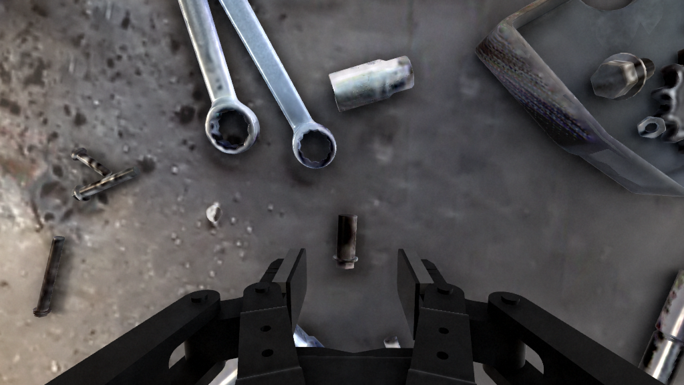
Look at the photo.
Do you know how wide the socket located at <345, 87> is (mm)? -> Width-wise, the socket located at <345, 87> comes in at 20 mm.
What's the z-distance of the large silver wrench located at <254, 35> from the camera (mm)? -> The large silver wrench located at <254, 35> lies at roughly 179 mm from the camera.
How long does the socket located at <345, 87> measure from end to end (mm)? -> The real-world length of the socket located at <345, 87> comes to approximately 43 mm.
